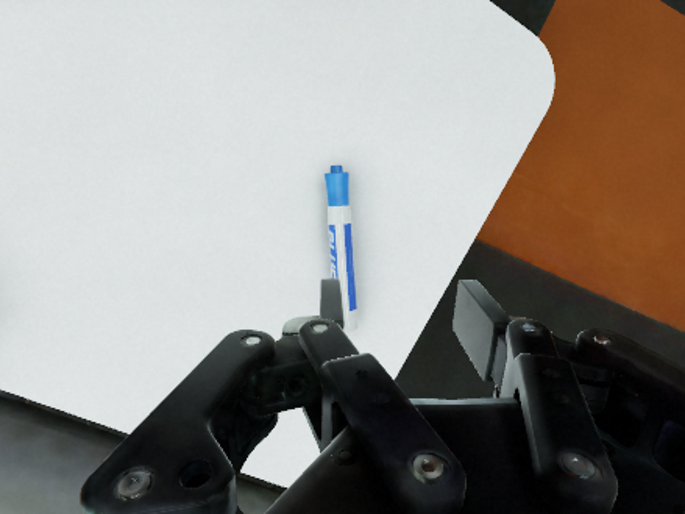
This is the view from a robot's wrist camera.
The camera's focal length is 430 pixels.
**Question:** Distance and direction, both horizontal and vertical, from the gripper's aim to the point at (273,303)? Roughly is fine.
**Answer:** 7 centimeters left and 7 centimeters down

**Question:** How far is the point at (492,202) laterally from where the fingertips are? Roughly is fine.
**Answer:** 10 centimeters right

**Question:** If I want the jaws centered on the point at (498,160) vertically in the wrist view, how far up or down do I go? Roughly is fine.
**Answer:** 3 centimeters up

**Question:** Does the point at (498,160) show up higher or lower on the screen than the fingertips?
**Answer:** higher

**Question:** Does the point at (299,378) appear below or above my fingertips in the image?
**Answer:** below

